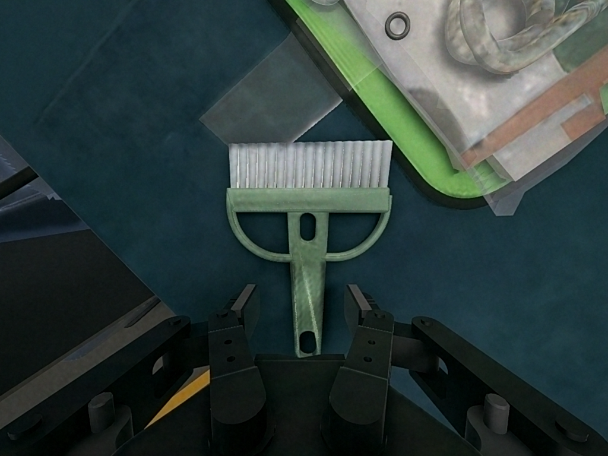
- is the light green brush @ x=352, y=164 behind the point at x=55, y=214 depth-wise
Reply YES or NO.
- NO
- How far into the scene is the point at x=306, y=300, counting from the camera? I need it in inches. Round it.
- 6 in.
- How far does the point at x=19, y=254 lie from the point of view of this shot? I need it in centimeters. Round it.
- 27 cm or so.
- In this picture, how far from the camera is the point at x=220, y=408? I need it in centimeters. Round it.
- I'd say 5 cm.
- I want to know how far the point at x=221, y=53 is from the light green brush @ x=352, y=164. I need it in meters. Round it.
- Around 0.11 m.
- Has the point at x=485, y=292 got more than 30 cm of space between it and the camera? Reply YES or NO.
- NO
